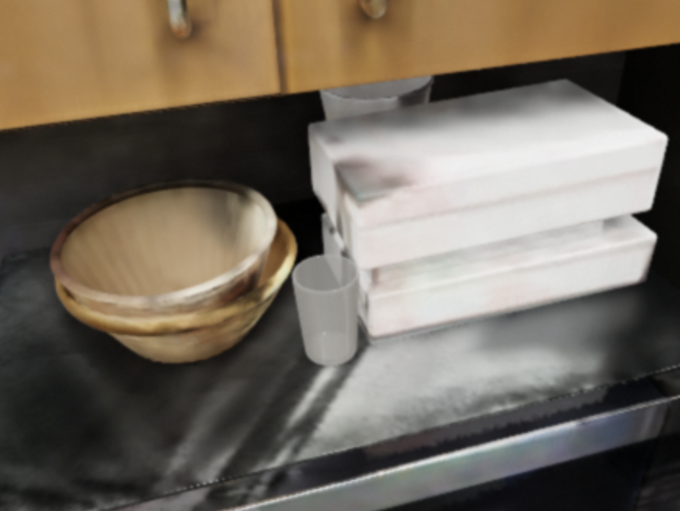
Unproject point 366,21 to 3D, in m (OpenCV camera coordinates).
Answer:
(0.015, -0.137, 0.413)

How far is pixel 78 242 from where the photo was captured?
19.93 inches

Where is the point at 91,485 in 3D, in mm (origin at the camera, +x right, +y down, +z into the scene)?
(-154, 142, 414)

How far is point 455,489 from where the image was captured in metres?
0.443

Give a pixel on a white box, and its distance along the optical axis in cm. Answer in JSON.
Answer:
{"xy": [456, 211], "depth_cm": 47.0}

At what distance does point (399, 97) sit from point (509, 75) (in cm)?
25.5

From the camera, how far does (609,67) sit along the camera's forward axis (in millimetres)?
798

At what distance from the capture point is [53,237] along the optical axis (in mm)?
762

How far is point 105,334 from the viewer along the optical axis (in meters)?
0.539

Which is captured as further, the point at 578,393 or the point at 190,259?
the point at 190,259

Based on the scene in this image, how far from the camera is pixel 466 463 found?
43.1 cm

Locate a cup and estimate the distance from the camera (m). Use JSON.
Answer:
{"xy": [330, 324], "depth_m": 0.470}

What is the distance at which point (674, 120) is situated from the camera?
0.717 meters

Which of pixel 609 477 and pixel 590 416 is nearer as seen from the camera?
pixel 590 416

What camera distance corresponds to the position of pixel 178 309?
0.432 meters

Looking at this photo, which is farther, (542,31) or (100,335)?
(100,335)

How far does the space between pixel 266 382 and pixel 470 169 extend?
20.2 centimetres

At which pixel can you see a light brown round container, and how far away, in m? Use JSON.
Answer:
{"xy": [167, 248], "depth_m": 0.558}

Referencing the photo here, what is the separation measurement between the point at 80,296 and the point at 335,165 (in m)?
0.193

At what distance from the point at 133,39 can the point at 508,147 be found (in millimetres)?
257
